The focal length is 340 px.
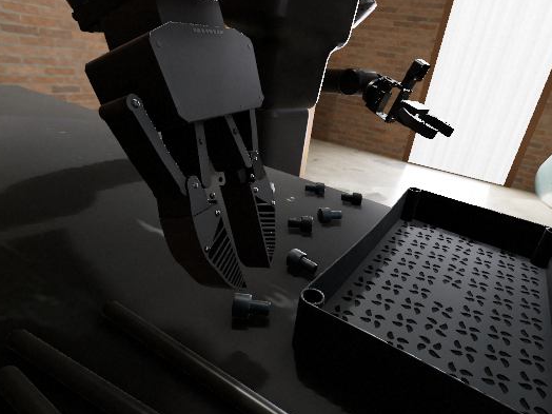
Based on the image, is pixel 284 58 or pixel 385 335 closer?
pixel 385 335

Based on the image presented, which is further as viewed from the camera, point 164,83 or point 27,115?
point 27,115

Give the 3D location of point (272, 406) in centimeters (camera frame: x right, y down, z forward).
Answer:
(-0.2, 12.3, 21.1)

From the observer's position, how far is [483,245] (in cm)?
44.6

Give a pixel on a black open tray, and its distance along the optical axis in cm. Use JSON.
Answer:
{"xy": [398, 374], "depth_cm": 21.6}

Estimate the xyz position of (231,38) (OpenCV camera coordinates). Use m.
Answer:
(-0.026, -0.098, 0.198)

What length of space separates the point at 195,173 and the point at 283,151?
70.4cm

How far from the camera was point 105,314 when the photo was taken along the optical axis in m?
0.273

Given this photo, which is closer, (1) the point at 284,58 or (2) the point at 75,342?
(2) the point at 75,342

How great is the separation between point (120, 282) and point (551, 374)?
37.3 centimetres

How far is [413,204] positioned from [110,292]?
391mm

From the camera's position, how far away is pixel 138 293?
1.017 ft

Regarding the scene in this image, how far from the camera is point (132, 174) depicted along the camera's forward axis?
553 mm

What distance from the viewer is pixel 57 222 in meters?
0.403

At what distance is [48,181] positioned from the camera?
1.635ft

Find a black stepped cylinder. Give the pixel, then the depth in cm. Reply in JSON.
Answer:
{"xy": [292, 260], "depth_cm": 35.4}

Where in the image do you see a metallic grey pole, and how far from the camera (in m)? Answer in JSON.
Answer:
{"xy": [135, 323], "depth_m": 0.261}

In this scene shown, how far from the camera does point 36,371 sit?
23.5 cm

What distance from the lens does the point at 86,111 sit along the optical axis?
2.941 ft

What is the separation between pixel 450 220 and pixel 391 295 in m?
0.200
